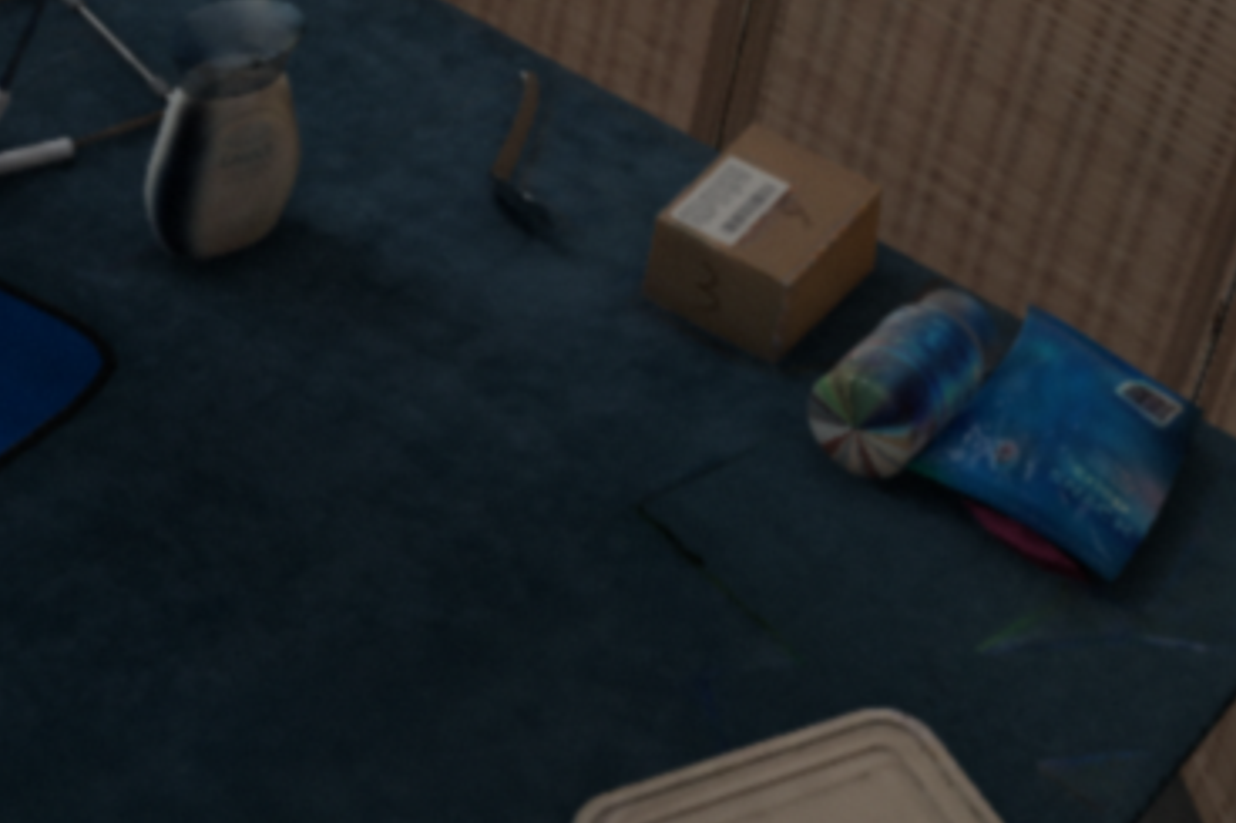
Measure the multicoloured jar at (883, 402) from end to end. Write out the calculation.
Actual size ≈ 10.3 cm
Endpoints: (830, 456), (963, 322)
Apparent size = √((963 - 830)² + (456 - 322)²) = 189 px
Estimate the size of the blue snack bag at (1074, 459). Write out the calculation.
Actual size ≈ 11.6 cm
Endpoints: (974, 396), (1158, 512)
Apparent size = √((1158 - 974)² + (512 - 396)²) = 218 px
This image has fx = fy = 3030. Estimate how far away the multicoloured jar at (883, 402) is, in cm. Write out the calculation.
Depth = focal length × actual size / apparent size = 3030 × 10.3 / 189 = 165.1 cm
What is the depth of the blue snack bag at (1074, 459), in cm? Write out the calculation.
Depth = focal length × actual size / apparent size = 3030 × 11.6 / 218 = 161.2 cm
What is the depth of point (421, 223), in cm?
174.5
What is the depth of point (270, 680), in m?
1.46
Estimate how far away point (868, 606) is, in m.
1.56
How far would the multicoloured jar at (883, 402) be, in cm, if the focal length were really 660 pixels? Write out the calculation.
Depth = focal length × actual size / apparent size = 660 × 10.3 / 189 = 36.0 cm
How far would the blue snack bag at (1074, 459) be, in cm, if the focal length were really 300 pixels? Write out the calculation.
Depth = focal length × actual size / apparent size = 300 × 11.6 / 218 = 16.0 cm
